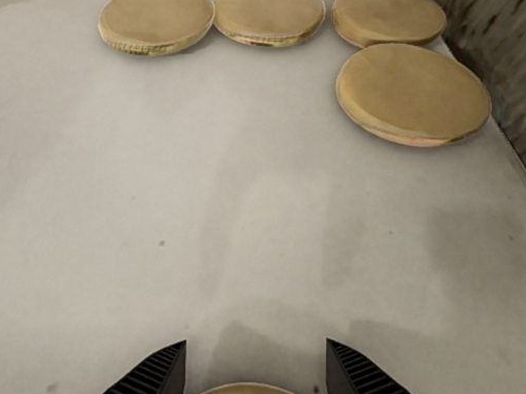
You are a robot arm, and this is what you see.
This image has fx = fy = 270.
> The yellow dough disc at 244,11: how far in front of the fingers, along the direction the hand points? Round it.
18 centimetres
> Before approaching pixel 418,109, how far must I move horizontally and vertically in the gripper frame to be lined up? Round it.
right by 16 centimetres, then up by 16 centimetres
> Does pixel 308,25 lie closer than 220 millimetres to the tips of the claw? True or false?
false
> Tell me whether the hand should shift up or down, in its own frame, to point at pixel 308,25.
up
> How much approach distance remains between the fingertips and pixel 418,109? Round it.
10 centimetres
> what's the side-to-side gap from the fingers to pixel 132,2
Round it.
left by 16 centimetres
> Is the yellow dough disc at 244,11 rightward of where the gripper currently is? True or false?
false
